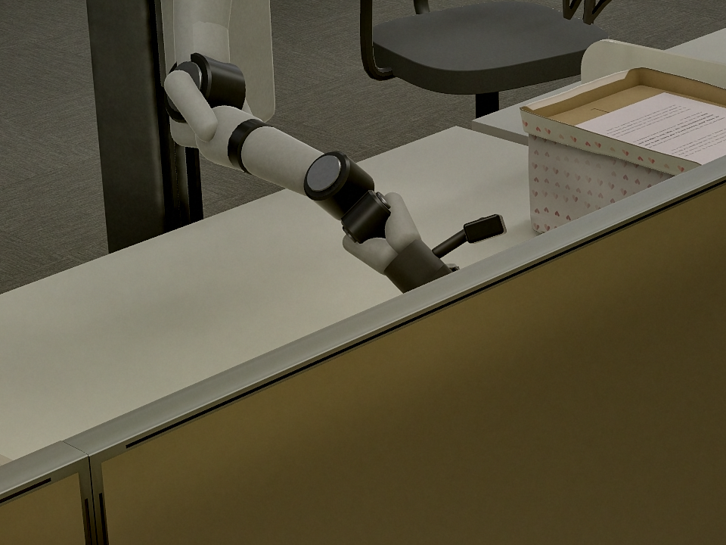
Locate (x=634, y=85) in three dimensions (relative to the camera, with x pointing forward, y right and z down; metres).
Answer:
(2.968, 0.386, -0.266)

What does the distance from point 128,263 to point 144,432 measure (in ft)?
3.452

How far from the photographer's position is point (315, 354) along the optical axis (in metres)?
1.938

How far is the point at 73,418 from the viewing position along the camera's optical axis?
241.6cm

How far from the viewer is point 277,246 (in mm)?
2879

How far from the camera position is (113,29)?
2914 millimetres

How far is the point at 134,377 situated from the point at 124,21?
61.7 cm

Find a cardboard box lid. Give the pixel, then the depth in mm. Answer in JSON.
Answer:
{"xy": [623, 90], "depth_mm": 2952}

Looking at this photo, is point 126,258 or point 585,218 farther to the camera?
point 126,258

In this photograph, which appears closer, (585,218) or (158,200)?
(585,218)

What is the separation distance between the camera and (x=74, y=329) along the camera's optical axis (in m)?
2.646

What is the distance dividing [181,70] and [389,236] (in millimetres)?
404

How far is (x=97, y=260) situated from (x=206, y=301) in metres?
0.221

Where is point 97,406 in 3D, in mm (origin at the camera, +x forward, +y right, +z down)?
(2441, -310, 157)

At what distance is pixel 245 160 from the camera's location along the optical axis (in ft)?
8.064

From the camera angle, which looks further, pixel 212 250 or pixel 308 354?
pixel 212 250

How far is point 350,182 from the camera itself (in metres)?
2.344

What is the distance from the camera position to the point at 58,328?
2649mm
